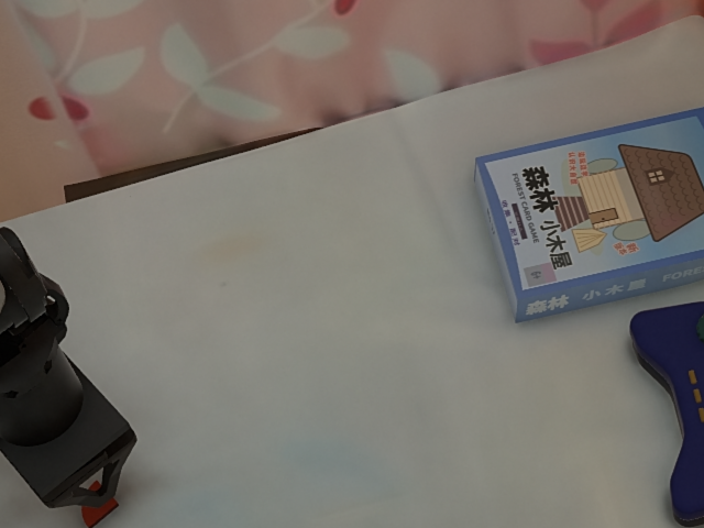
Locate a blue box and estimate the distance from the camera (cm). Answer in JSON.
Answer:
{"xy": [633, 201], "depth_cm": 102.0}

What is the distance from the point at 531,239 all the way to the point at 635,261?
0.241 ft

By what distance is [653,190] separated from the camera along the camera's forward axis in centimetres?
102.3

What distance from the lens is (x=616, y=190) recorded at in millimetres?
1028

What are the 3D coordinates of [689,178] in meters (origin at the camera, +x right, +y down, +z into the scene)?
(0.239, -0.060, 1.025)

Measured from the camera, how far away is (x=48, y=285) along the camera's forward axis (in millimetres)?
800

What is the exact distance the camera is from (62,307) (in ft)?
2.670

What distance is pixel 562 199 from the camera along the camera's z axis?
1031 mm

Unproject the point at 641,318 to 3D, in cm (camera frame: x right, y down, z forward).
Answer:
(19.1, 3.6, 95.7)

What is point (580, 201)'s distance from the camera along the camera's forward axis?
1027mm

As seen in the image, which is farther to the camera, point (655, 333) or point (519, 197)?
point (519, 197)

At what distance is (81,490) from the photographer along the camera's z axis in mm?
915

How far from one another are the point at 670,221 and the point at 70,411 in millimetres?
429

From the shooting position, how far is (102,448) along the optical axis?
857mm

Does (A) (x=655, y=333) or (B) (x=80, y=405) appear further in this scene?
(A) (x=655, y=333)

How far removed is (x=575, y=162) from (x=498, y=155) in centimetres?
5.6

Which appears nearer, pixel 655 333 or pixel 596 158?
pixel 655 333

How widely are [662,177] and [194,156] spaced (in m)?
0.365
